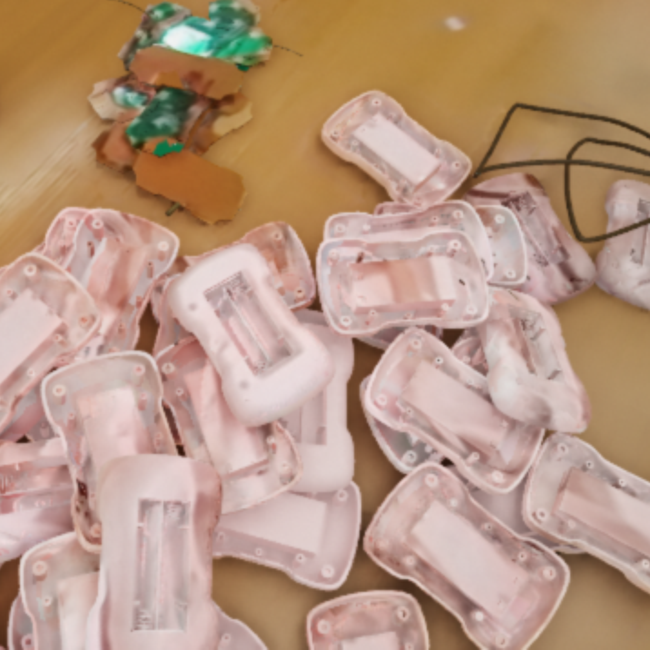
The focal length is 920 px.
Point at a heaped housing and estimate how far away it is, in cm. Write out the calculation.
Position in the image: (157, 578)
Edges: (101, 551), (212, 554)
Span in pixels = √((212 − 101)² + (554 − 551)²) = 111 px
Real span ≈ 4.5 cm
Distance = focal length × real span / span in pixels = 920 × 4.5 / 111 = 37.3 cm
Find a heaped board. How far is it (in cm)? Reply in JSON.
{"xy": [126, 100], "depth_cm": 58.1}
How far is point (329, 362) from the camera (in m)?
0.431
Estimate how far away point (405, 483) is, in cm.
44.5
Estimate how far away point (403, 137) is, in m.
0.583
